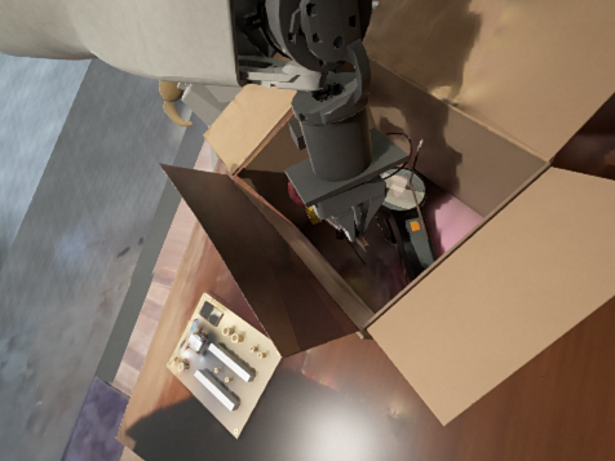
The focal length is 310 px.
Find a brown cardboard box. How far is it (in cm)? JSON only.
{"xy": [445, 26], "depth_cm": 30.7}
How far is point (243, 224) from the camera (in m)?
0.327
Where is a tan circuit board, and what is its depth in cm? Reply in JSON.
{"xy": [243, 371], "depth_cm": 52.3}
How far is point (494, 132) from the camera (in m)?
0.274
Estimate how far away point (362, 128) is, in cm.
25.1
